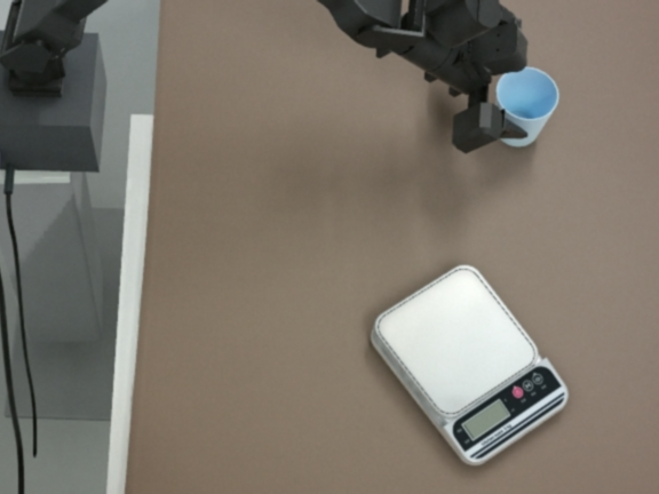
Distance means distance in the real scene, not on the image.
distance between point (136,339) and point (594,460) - 2 feet
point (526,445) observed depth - 5 feet
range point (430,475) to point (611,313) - 1 foot
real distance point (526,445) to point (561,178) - 1 foot
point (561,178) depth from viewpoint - 6 feet
